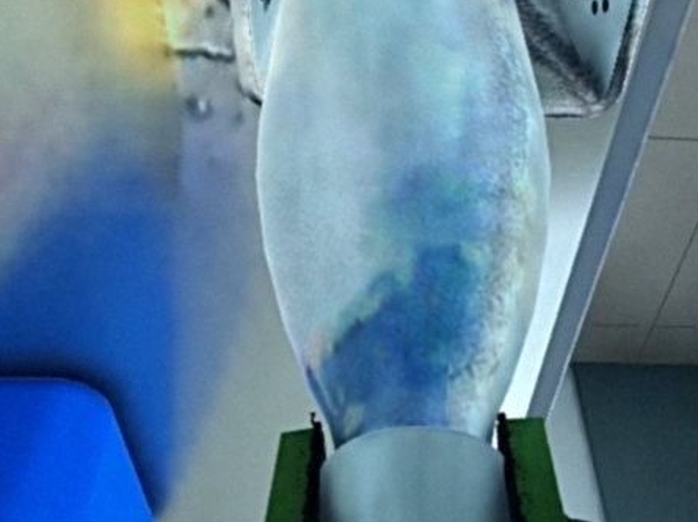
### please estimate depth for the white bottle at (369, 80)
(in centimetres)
Approx. 16.9 centimetres.

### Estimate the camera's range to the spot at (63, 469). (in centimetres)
Approx. 62.7 centimetres.

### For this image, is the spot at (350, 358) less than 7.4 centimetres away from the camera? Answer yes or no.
No.

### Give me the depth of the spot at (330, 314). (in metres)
Approx. 0.151 metres.

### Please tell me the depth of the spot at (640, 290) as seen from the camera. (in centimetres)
Approx. 193.9 centimetres.

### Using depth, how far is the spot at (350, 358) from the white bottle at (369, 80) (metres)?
Approx. 0.062 metres.

